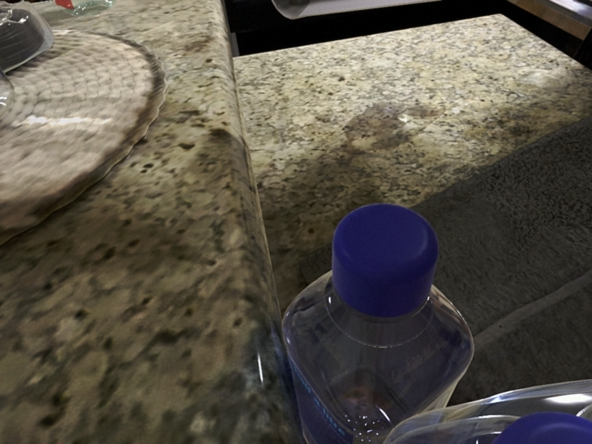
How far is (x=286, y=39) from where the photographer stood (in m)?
1.724

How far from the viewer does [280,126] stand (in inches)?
19.38

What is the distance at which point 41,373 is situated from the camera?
16.5 cm

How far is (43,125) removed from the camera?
29.8cm

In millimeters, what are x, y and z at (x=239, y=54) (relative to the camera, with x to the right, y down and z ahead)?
(-214, -631, 1528)

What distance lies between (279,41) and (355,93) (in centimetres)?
134.3

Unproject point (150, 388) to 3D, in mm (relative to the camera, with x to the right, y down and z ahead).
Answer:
(-56, 64, 157)

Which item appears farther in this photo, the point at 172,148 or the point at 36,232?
the point at 172,148

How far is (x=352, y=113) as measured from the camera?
499mm

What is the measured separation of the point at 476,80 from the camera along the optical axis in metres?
0.530

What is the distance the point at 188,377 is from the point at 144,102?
0.739 ft

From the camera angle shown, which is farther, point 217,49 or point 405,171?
point 405,171

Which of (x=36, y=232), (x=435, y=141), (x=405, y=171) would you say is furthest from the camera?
(x=435, y=141)

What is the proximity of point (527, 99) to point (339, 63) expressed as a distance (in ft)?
0.833

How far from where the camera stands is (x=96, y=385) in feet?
0.523

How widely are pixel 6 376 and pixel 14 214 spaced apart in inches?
4.01

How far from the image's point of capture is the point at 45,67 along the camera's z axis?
37.1 centimetres

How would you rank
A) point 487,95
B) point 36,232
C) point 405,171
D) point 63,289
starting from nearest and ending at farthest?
point 63,289, point 36,232, point 405,171, point 487,95

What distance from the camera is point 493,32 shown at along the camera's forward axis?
2.058 feet

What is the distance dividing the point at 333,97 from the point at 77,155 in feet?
1.135

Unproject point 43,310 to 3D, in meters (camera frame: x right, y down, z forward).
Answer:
(-0.116, 0.041, 0.187)

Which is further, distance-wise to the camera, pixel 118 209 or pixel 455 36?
pixel 455 36

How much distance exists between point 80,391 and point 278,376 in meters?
0.077
